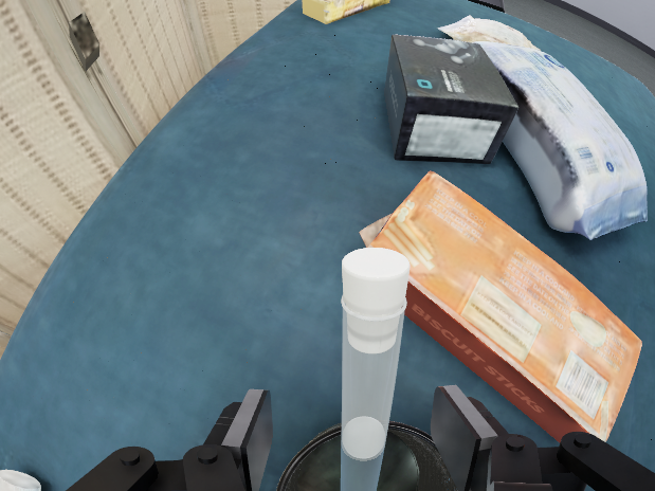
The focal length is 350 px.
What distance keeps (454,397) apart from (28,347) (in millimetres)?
350

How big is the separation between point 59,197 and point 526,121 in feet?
1.775

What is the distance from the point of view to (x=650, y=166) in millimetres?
334

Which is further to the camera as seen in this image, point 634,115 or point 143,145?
point 634,115

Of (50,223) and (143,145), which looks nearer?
(143,145)

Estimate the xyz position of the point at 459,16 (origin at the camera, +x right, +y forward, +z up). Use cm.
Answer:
(22.7, 48.2, 39.3)

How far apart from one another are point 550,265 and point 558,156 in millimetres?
100

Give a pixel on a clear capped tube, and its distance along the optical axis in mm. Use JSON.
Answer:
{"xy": [363, 404], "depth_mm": 108}

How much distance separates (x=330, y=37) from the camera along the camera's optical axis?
1.412 ft

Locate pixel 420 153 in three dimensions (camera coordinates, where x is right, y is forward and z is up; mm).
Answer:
(87, 310, 85)

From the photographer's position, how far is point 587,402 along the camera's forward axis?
0.169 metres

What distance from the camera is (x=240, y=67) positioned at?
1.309ft

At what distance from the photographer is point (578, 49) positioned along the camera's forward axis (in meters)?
0.469

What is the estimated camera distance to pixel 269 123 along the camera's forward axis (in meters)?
0.347

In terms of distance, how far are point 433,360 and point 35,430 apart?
34.2 cm

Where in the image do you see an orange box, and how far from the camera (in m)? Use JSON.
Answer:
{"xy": [550, 319], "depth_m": 0.197}

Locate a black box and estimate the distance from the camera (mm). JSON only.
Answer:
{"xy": [465, 115], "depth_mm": 267}

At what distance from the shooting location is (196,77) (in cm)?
74.9

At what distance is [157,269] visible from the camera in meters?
0.271

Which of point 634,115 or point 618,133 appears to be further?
point 634,115
